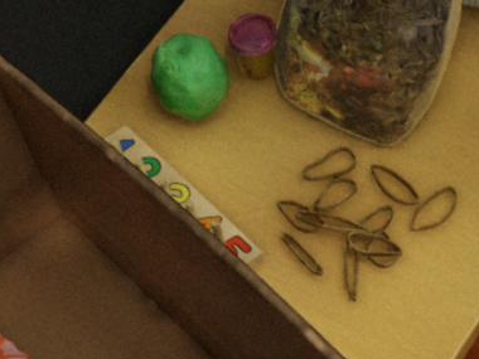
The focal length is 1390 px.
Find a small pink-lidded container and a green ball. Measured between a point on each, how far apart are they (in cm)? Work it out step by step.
Small pink-lidded container: at (255, 68), depth ≈ 138.4 cm
Green ball: at (207, 79), depth ≈ 134.5 cm
Offset across the image ≈ 5.1 cm
Depth offset = 138.4 - 134.5 = 3.9 cm
Total distance = sqrt(offset across the image^2 + depth offset^2) = sqrt(5.1^2 + 3.9^2) = 6.4 cm
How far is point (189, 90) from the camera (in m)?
1.344
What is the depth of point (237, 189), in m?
1.346
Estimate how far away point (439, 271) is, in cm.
126.8
